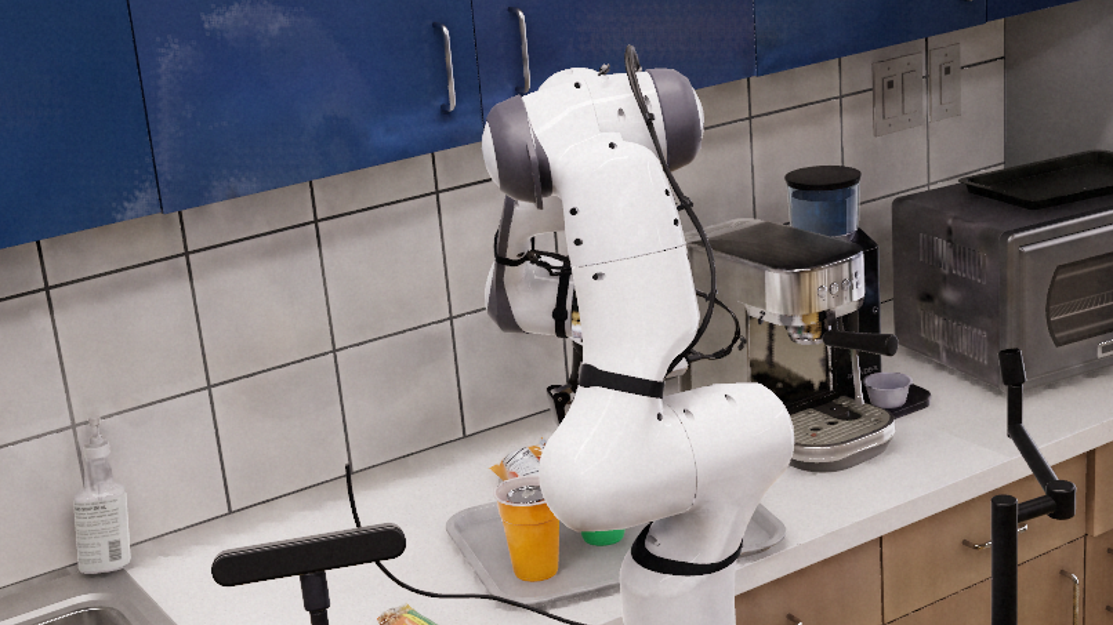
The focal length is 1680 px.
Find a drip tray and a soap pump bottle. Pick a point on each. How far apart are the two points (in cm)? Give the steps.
Drip tray: at (807, 453), depth ≈ 240.0 cm
Soap pump bottle: at (97, 500), depth ≈ 229.3 cm
Gap across the image ≈ 99.2 cm
Depth gap = 240.0 − 229.3 = 10.7 cm
Straight-line distance = √(gap across the image² + depth gap²) = √(99.2² + 10.7²) = 99.8 cm
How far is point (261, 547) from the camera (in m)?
1.496
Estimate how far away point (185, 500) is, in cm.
243.5
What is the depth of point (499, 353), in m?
2.665
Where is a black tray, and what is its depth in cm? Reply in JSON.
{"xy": [1041, 177], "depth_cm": 278.1}
